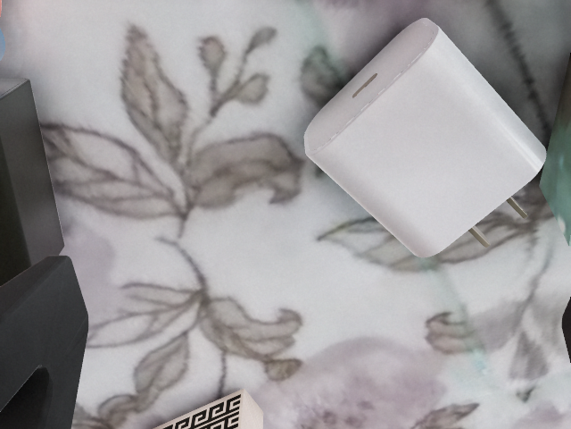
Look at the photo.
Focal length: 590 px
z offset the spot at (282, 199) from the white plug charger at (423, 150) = 4 cm
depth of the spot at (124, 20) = 15 cm
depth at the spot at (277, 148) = 17 cm
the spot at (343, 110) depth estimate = 15 cm
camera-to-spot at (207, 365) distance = 21 cm
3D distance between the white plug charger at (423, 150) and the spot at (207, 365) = 11 cm
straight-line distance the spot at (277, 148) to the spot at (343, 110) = 3 cm
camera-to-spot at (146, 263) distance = 19 cm
